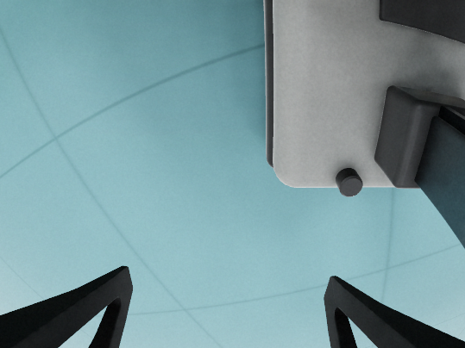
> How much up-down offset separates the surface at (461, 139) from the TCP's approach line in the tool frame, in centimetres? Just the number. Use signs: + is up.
+5.4
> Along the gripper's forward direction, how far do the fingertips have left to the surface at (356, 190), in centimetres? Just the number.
28.0
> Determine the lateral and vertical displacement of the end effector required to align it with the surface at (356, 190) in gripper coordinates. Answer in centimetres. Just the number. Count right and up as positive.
(+19.0, -6.8)
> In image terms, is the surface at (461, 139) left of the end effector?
No
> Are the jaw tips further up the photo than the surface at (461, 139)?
No
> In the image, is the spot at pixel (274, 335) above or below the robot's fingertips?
Below
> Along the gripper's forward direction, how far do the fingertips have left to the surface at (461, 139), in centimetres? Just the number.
13.5
